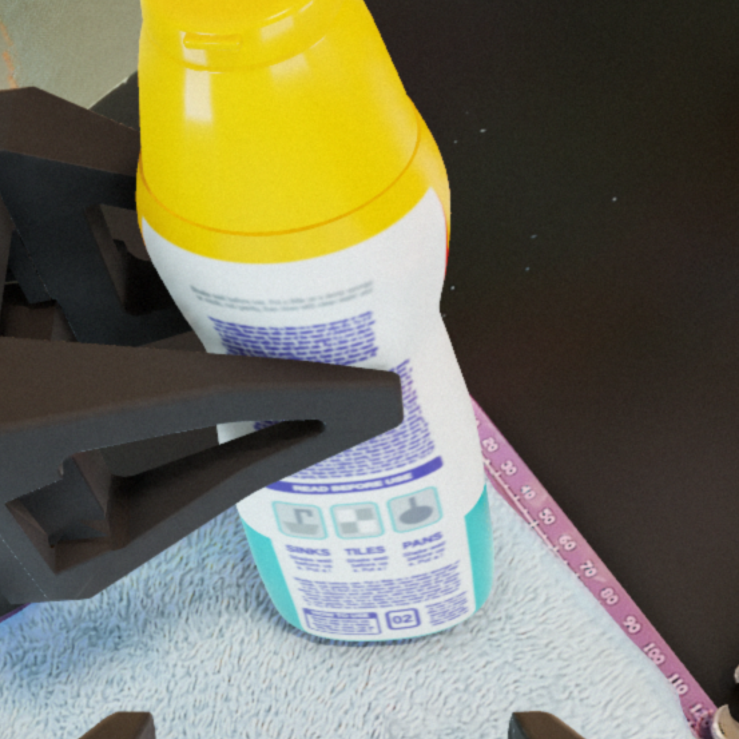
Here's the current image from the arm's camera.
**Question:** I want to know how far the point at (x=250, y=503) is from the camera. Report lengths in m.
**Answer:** 0.263

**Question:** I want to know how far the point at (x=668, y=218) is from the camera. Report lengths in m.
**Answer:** 0.410

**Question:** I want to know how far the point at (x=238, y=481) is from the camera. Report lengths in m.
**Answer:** 0.223

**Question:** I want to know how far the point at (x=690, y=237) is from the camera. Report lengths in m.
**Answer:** 0.404

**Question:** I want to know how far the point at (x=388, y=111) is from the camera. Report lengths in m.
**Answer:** 0.174

